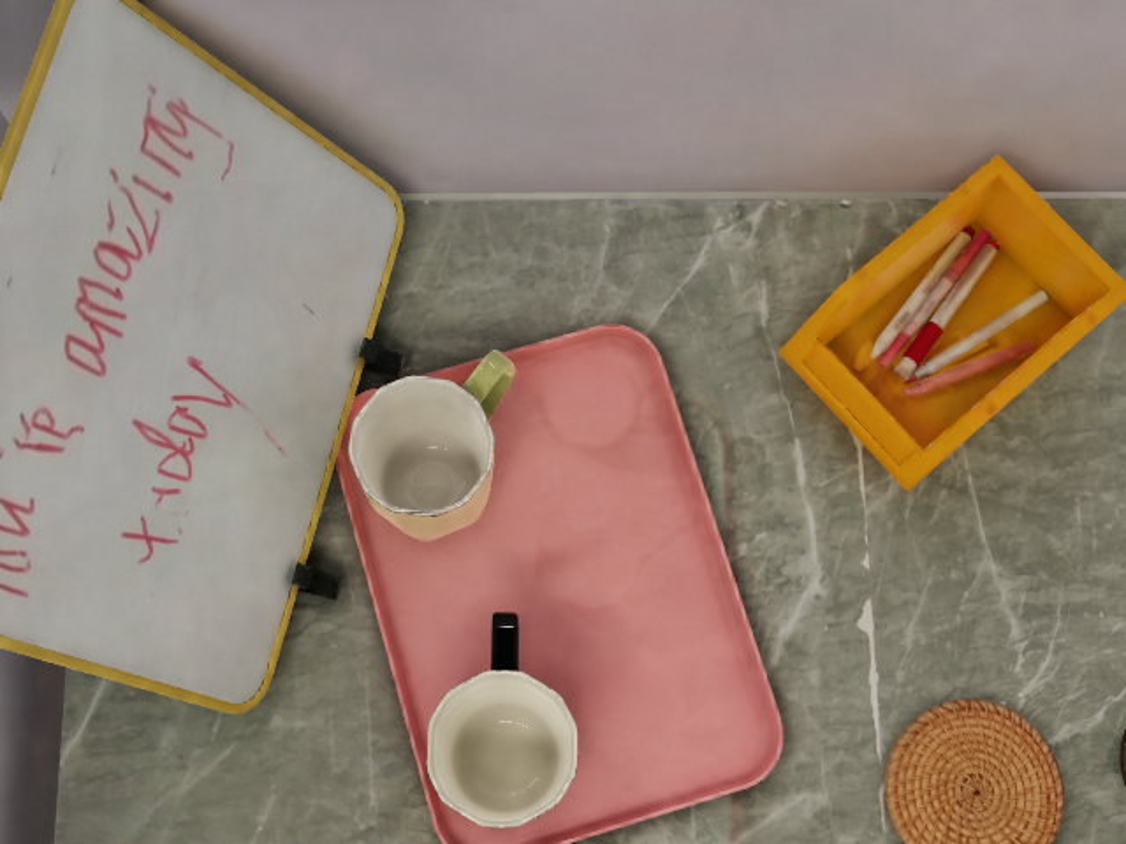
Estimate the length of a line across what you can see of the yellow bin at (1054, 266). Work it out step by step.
Real size ~ 18.6 cm
Opposite edges: (839, 419), (1064, 221)
Size in pixels = sqrt((1064 - 839)**2 + (419 - 221)**2) = 300 px
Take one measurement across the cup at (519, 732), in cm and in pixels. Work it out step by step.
Real size ~ 8.1 cm
Opposite edges: (450, 690), (576, 767)
Size in pixels = sqrt((576 - 450)**2 + (767 - 690)**2) = 148 px
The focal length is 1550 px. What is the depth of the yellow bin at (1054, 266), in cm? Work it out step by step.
Depth = focal length * real size / size in pixels = 1550 * 18.6 / 300 = 96.1 cm
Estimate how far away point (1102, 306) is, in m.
0.957
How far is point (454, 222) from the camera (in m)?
1.048
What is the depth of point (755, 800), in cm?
95.4
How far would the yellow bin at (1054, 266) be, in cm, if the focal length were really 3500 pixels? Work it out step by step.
Depth = focal length * real size / size in pixels = 3500 * 18.6 / 300 = 217.0 cm
